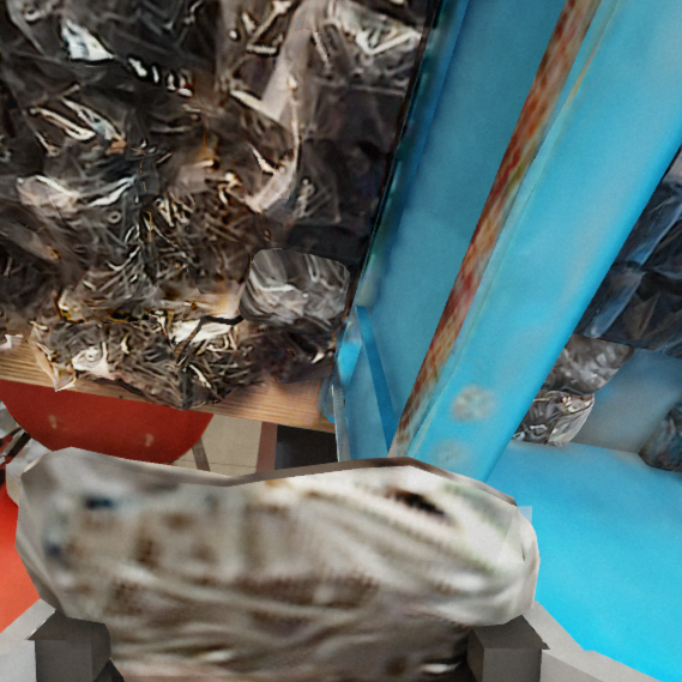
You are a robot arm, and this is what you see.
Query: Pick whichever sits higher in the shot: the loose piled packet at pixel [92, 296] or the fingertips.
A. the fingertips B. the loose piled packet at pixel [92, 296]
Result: B
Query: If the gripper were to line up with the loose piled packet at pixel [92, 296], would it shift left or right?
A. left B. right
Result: A
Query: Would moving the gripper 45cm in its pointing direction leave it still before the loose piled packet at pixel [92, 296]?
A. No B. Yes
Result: A
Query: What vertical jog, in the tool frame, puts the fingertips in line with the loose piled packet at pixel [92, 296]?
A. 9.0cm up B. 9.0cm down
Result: A
